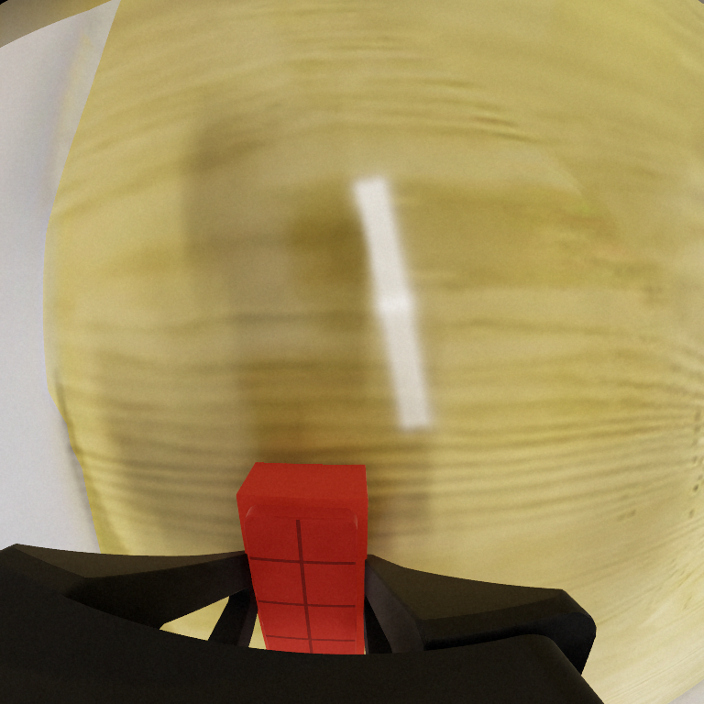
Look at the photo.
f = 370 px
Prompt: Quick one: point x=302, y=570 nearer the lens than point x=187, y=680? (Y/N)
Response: N.

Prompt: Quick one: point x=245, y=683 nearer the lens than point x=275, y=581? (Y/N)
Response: Y.

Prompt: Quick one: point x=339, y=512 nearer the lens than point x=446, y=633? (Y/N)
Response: N.

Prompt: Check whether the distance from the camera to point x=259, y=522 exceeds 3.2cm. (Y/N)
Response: Y.

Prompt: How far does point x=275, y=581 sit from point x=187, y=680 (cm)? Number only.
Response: 6.7

